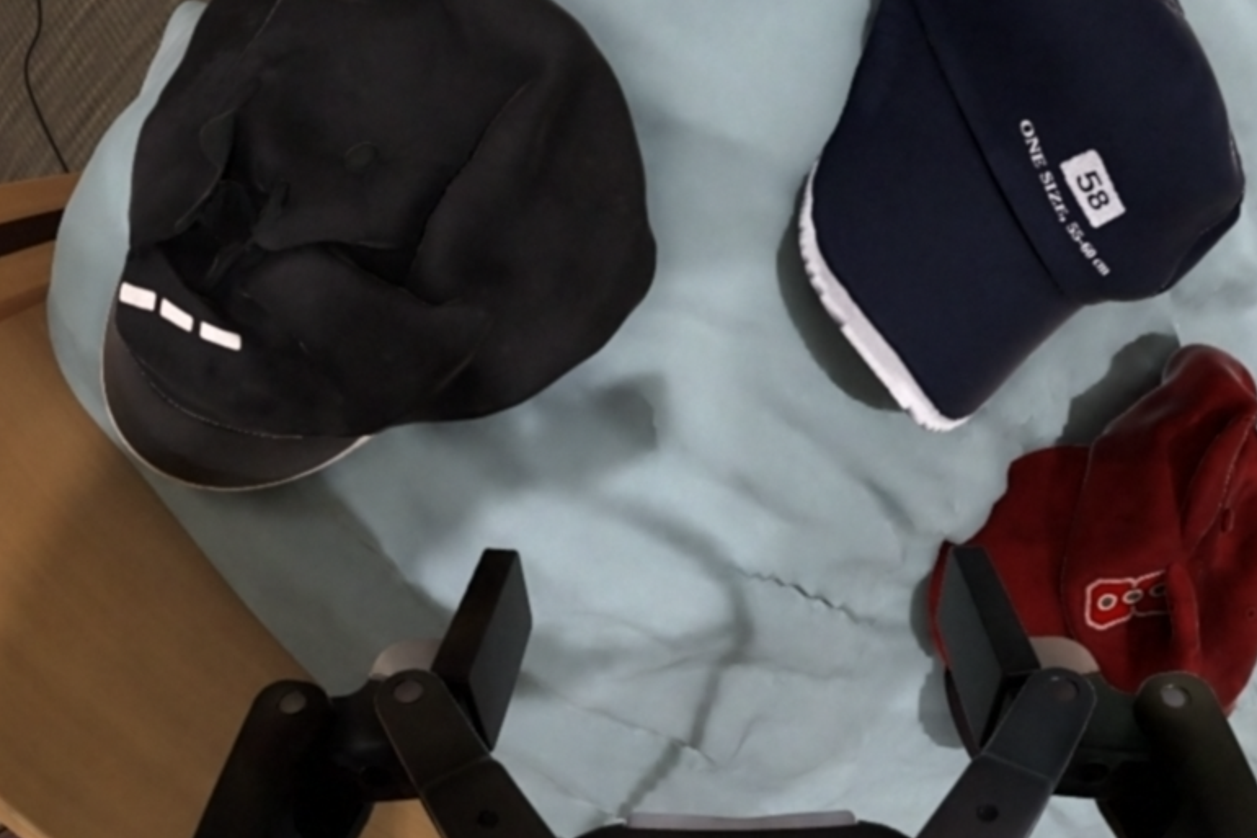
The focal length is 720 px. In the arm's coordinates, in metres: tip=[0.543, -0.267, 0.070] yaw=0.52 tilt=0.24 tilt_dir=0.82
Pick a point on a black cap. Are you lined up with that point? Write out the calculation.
Black cap: pixel (366, 72)
Where the gripper would land: (648, 362)
Gap right in the image: about -0.092 m
Gap up in the image: about 0.113 m
Image right, in the arm's axes = (cos(yaw), sin(yaw)) = (cos(0.52), sin(0.52)) = (0.868, 0.497)
Image up, in the arm's axes = (-sin(yaw), cos(yaw)) = (-0.497, 0.868)
Move = gap right * image right + gap up * image up = -0.092 * (0.868, 0.497) + 0.113 * (-0.497, 0.868) = (-0.136, 0.052) m
Target = tip + move = (0.543, -0.267) + (-0.136, 0.052) = (0.407, -0.215) m
Length of the move = sqrt((-0.136)^2 + 0.052^2) = 0.146 m
Lined up (within 0.02 m)? 0.146 >= 0.02, so no
